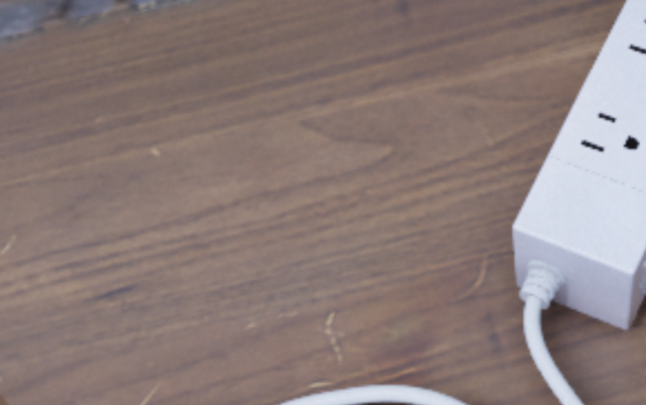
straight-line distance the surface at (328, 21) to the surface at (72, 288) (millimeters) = 150
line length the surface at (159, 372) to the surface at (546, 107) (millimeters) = 181
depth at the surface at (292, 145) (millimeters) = 620
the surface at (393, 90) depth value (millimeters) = 626
